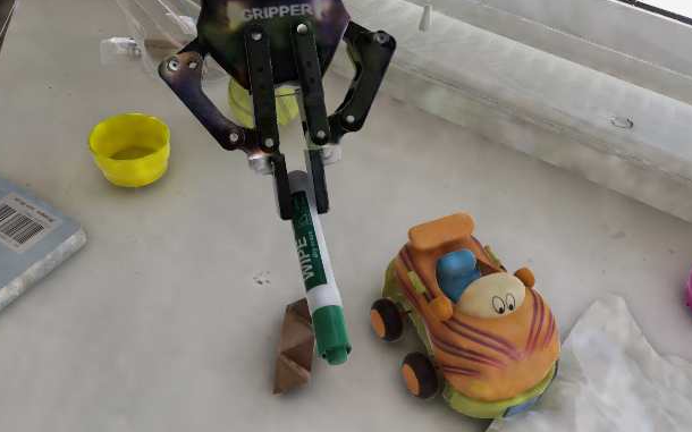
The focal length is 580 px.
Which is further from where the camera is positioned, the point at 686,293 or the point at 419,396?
the point at 686,293

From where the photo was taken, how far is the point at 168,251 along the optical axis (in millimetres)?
414

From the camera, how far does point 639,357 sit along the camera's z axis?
0.39 metres

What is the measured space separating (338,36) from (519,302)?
0.18m

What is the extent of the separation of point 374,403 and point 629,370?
17.2cm

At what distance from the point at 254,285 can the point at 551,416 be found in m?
0.20

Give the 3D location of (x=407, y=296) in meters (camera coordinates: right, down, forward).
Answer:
(0.039, 0.051, 0.368)

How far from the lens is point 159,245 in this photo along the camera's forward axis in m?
0.42

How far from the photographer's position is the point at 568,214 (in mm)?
479

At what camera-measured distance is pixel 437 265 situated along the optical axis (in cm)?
36.0

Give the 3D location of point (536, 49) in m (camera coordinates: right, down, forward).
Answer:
(0.171, -0.150, 0.521)

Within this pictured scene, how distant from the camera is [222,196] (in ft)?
1.50

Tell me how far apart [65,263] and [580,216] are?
39.5 centimetres

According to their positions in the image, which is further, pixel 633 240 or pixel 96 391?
pixel 633 240

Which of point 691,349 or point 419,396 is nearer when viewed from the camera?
point 419,396

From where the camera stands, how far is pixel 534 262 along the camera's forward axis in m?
0.44

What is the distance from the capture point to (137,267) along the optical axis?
1.318ft
